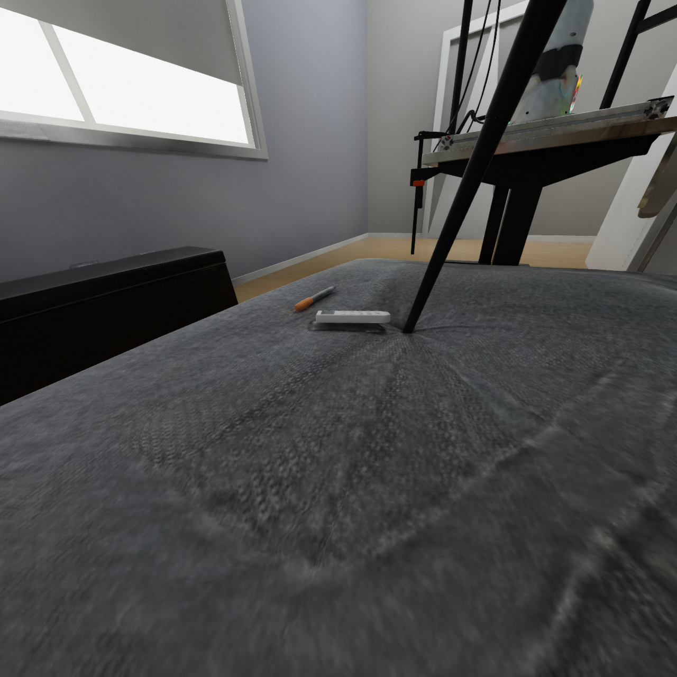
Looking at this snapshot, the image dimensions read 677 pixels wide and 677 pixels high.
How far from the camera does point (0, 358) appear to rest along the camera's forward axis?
2.705ft

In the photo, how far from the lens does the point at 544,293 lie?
18.37 inches

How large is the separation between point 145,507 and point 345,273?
2.141ft

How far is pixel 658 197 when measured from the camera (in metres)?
0.712

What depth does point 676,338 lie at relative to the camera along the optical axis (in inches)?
12.65

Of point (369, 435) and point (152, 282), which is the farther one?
point (152, 282)

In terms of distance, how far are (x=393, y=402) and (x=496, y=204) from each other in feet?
6.398

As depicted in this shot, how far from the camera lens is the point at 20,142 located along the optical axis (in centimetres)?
107.2

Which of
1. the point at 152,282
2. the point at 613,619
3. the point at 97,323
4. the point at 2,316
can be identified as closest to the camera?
the point at 613,619

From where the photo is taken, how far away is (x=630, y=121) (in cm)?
59.9

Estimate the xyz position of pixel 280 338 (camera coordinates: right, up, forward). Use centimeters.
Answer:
(-10.0, 0.0, 40.8)

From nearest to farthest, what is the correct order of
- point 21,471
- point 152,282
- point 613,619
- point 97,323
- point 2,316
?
point 613,619, point 21,471, point 2,316, point 97,323, point 152,282

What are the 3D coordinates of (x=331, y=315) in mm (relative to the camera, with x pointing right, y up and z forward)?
(-12, 41, 425)

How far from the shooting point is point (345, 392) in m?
0.277

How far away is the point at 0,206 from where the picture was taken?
1068 millimetres

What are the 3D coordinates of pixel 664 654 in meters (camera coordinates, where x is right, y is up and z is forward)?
(0.149, -0.144, 0.108)

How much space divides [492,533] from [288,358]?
0.279 m

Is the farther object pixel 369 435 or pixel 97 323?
pixel 97 323

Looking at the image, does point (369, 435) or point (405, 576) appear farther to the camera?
point (369, 435)

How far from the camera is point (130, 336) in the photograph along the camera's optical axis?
1104 millimetres

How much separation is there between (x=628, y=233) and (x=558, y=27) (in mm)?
1369

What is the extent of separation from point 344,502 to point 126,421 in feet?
0.852

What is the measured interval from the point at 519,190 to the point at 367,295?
0.665 meters
